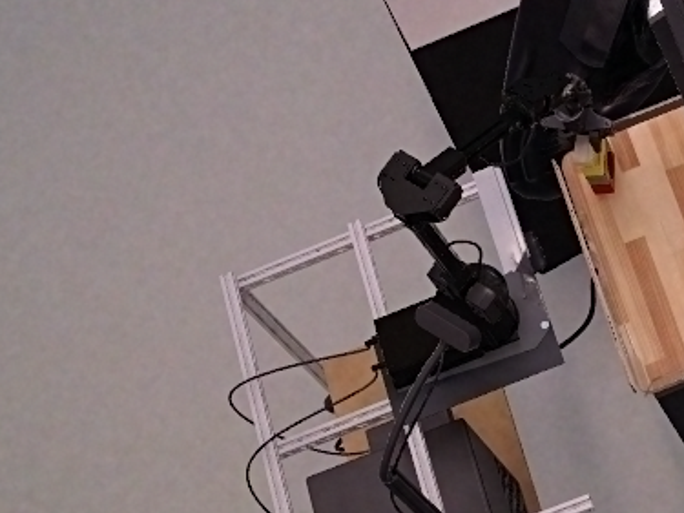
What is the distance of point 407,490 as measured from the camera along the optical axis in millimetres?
2701

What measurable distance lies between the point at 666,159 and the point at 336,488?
66.7 cm

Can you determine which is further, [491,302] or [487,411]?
[487,411]

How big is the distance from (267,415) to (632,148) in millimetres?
650

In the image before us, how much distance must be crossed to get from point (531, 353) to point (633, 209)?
0.260m

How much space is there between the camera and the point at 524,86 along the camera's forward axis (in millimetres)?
2715

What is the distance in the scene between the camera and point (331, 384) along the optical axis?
3423 mm

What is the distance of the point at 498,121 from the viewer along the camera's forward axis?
105.52 inches

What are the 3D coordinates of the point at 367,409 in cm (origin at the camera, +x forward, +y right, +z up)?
(297.4, 3.6, -21.8)

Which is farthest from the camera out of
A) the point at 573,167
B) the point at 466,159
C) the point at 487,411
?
the point at 487,411

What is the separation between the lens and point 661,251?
2906 mm

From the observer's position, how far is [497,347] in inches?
113.97

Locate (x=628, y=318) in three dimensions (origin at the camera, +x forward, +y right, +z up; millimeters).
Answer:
(2882, 397, -86)

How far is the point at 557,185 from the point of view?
129.73 inches

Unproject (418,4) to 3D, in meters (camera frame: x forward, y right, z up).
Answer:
(3.276, 0.121, 0.397)

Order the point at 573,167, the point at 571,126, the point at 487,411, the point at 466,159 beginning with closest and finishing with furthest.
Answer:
the point at 466,159 < the point at 571,126 < the point at 573,167 < the point at 487,411

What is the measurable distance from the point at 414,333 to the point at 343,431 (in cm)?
19.8

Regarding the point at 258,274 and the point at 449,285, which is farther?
the point at 258,274

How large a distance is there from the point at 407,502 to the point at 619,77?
76.9 cm

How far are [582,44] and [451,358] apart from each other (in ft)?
1.777

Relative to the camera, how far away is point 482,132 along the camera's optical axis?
2665 mm

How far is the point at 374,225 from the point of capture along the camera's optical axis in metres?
3.095

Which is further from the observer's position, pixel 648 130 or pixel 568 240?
pixel 568 240
